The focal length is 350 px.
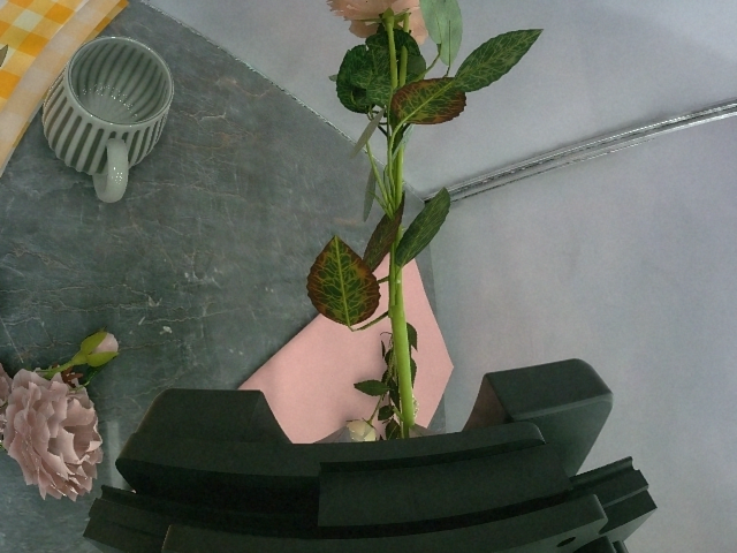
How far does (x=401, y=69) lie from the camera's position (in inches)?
6.48

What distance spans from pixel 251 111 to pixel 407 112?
1.064ft

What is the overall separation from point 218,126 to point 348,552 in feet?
1.299

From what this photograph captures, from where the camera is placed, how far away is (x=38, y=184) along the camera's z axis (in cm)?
17.2

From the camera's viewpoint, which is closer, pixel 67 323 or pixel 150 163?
pixel 67 323

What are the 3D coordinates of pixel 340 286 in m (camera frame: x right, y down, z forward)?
(-0.011, 0.004, 0.136)

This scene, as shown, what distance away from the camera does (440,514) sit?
0.030 metres

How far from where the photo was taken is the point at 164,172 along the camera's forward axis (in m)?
0.271

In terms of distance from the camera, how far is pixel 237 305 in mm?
311

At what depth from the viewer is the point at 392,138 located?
0.424 ft

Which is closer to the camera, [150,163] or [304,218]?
[150,163]

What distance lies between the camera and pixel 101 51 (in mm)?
174

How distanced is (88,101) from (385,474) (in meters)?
0.343

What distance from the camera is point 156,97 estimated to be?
23.4cm

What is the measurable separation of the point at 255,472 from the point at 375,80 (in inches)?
7.54

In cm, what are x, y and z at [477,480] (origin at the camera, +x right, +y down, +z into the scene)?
(1.2, 2.3, 3.4)

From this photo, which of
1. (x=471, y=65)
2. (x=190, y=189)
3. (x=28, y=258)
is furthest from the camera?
(x=190, y=189)
